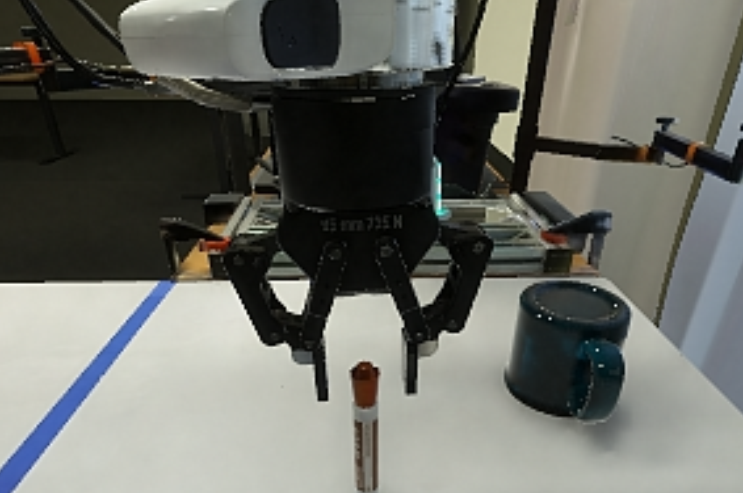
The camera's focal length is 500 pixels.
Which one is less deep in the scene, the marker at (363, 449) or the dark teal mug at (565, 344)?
The marker.
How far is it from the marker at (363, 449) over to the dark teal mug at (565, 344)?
19.6 centimeters.
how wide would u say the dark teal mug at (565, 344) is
9.8 centimeters.
